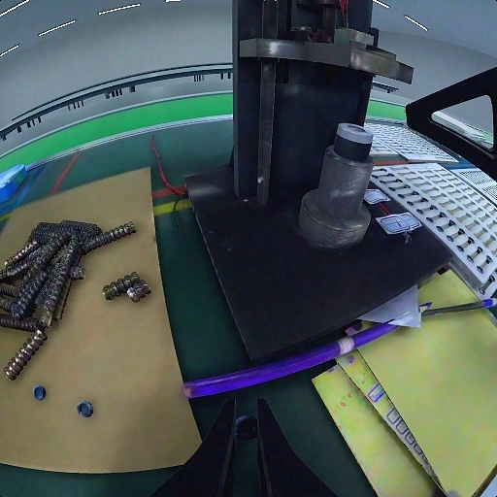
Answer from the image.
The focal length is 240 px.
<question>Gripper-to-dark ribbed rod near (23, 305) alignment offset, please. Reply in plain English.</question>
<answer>173 mm left and 6 mm up, roughly.</answer>
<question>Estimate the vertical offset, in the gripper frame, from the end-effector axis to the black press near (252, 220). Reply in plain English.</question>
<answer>Roughly 52 mm up.</answer>
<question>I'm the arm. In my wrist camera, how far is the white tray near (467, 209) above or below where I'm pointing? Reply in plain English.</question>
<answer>73 mm up.</answer>
